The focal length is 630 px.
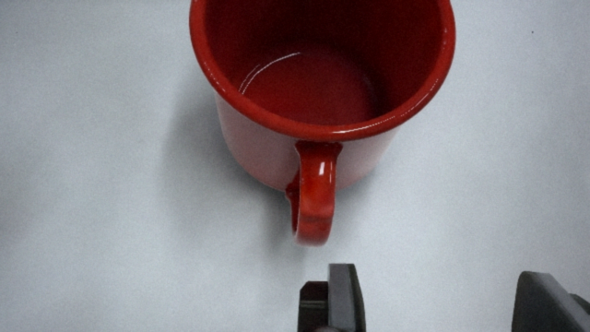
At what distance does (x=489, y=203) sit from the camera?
0.283 metres

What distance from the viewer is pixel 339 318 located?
0.130 metres

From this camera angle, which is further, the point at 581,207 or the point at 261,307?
the point at 581,207

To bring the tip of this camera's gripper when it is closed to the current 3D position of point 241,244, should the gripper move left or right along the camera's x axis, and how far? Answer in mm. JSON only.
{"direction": "left", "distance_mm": 59}

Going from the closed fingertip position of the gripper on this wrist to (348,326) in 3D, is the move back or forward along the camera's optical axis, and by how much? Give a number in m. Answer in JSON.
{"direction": "back", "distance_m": 0.039}

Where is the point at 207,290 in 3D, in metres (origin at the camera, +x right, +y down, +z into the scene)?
(-0.036, 0.052, 0.262)

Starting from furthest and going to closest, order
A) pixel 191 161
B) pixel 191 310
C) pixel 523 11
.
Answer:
pixel 523 11, pixel 191 161, pixel 191 310

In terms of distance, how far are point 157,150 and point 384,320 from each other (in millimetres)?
124

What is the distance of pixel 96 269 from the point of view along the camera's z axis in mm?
263

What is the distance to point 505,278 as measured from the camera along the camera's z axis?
272 millimetres

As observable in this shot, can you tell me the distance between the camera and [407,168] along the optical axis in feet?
0.942

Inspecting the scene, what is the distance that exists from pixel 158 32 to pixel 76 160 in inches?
2.91

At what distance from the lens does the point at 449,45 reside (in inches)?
8.39

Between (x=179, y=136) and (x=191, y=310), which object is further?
(x=179, y=136)

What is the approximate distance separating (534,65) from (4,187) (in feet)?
0.836

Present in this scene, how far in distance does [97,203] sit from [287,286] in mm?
90

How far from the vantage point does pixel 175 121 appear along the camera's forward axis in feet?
0.947

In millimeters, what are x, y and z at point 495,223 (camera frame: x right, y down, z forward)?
(90, 26, 280)

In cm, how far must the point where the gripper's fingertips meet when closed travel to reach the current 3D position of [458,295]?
10.9

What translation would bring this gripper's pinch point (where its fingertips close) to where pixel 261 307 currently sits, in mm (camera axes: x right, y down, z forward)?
(-50, 24, 95)

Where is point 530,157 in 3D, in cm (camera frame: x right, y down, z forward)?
(11.0, -0.4, 29.3)

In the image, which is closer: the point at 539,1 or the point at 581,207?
the point at 581,207

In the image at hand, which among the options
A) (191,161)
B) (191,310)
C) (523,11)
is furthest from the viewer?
(523,11)

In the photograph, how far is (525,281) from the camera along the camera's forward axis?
156 millimetres

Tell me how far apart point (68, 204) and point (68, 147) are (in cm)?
2.7

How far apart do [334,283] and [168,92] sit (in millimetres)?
173

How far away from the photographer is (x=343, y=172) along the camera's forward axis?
248 mm
